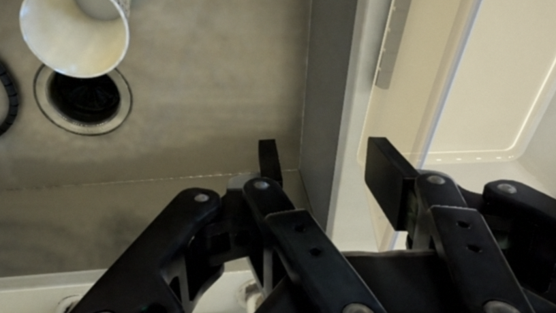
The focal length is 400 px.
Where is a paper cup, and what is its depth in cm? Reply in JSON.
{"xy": [91, 39], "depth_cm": 40.4}
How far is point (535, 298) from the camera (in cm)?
8.2
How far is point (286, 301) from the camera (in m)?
0.08
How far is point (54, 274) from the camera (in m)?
0.44
